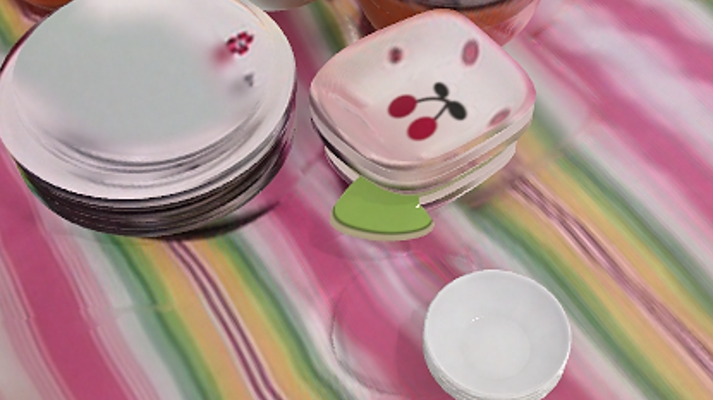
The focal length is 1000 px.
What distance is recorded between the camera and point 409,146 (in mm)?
587

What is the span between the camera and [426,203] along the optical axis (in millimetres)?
583

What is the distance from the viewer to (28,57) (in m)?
0.61

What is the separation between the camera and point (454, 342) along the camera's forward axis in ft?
1.77

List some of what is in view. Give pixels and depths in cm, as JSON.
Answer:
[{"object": "small white dish", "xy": [480, 345], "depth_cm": 54.1}]

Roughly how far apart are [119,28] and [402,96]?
187 millimetres

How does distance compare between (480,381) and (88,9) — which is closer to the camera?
(480,381)

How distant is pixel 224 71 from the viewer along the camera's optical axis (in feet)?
2.04

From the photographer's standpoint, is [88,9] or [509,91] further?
[88,9]

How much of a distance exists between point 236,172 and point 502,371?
18.9 centimetres

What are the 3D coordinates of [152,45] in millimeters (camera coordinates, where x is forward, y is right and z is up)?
(641, -129, 98)

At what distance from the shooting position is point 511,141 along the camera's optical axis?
57.4 cm

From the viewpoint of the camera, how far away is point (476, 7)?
62.5 centimetres

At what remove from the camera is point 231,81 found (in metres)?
0.62

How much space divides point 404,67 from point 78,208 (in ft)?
0.69

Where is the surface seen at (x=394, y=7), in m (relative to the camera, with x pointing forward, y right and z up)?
(0.644, 0.024, 0.123)

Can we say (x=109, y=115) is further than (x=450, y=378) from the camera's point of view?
Yes

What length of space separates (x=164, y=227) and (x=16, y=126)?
0.354 ft
